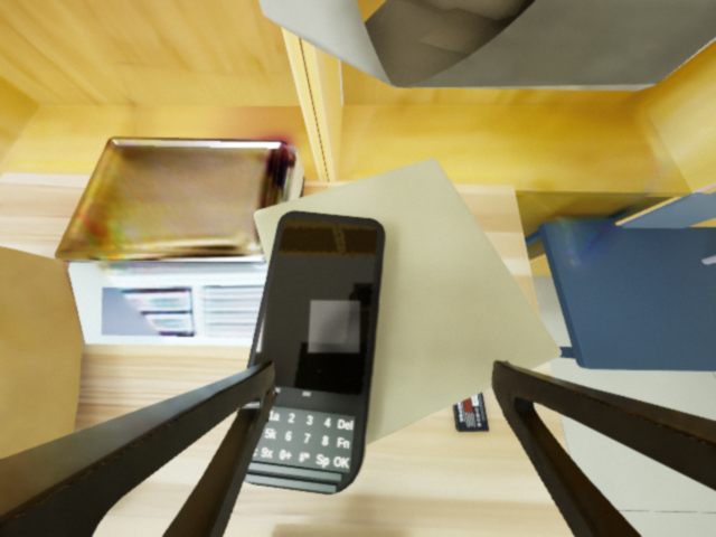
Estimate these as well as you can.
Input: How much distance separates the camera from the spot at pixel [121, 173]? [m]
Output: 0.350
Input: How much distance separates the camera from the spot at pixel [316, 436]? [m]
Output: 0.107
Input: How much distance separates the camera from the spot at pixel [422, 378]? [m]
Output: 0.138
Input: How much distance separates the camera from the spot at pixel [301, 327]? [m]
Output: 0.121
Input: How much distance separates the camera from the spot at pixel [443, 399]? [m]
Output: 0.134
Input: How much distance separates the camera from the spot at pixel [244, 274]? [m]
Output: 0.315
